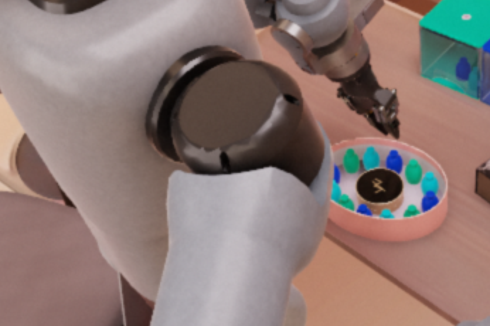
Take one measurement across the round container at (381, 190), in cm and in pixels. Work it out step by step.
Physical size: about 7.0 cm
Edge pixels: (356, 194), (403, 188)
Apparent size = sqrt((403 - 356)^2 + (194 - 188)^2) = 47 px
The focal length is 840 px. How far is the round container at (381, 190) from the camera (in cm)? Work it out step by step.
Distance from the camera = focal length * physical size / apparent size = 840 * 7.0 / 47 = 125.1 cm
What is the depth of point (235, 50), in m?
0.686
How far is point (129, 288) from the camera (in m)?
1.034
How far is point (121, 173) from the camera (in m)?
0.700
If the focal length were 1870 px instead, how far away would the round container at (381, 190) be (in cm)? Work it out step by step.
Distance from the camera = focal length * physical size / apparent size = 1870 * 7.0 / 47 = 278.5 cm
